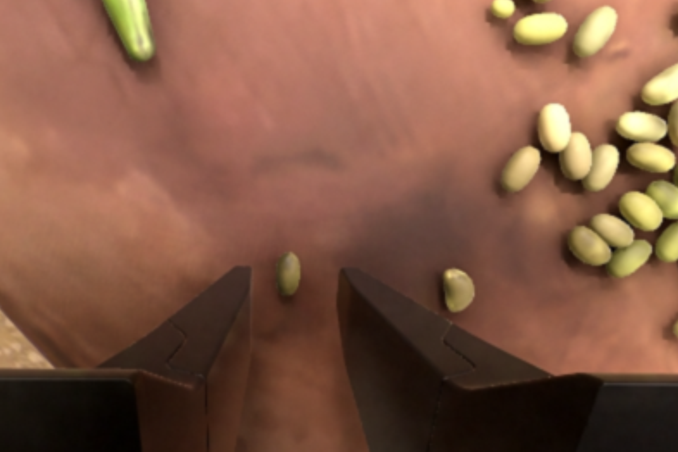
Compared with the jaws, is the bean pod at (123, 0) on the left or the right?
Answer: left
Compared with the jaws, is the spot at (43, 344) on the left or the right?
Answer: left
What vertical offset, in the gripper frame, lies between the bean pod at (123, 0) and the gripper's approach axis? In m, please. Round it.
Answer: 0.06 m up
